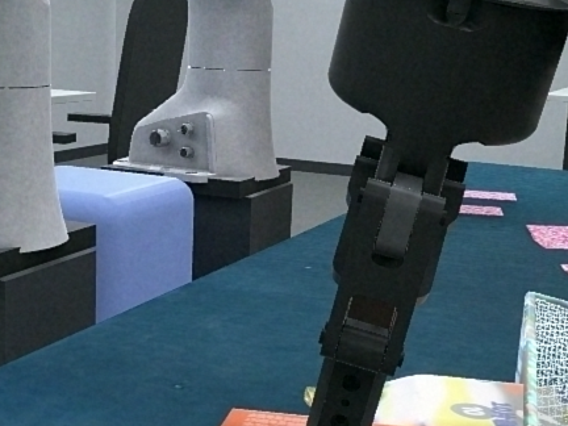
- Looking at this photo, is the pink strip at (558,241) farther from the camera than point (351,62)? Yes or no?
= yes
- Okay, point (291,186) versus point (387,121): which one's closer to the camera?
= point (387,121)
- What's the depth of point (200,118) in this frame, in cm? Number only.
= 133
